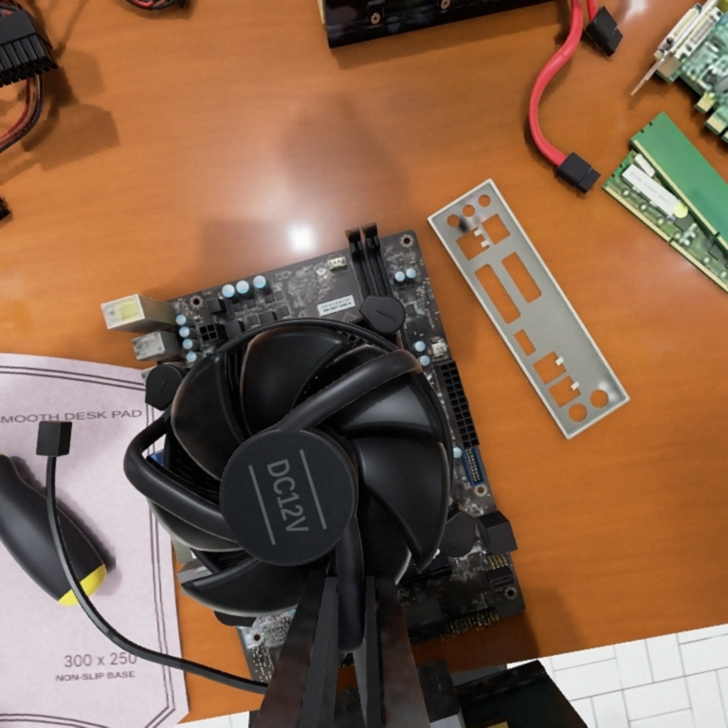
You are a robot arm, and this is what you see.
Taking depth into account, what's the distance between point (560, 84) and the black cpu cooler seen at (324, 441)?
The Euclidean distance from point (560, 84) to the black cpu cooler seen at (324, 441) measures 262mm.

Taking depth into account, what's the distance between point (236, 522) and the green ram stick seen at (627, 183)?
The Euclidean distance from point (236, 522) to the green ram stick seen at (627, 183) measures 270mm.

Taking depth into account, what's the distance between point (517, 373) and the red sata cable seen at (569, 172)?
The Euclidean distance from point (517, 373) to the red sata cable seen at (569, 172) measures 124mm.

